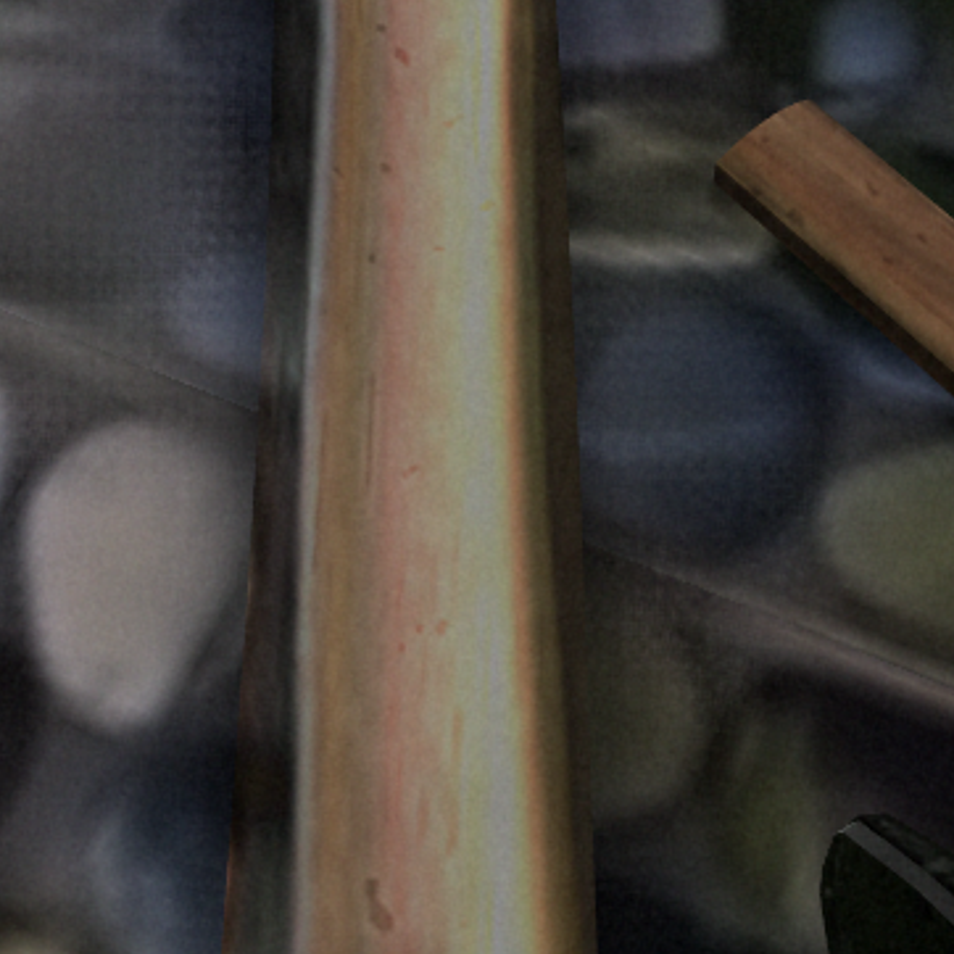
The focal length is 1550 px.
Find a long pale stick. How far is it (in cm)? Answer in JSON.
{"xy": [412, 151], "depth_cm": 21.2}
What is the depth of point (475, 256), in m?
0.206
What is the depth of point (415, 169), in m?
0.211
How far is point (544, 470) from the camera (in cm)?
19.2
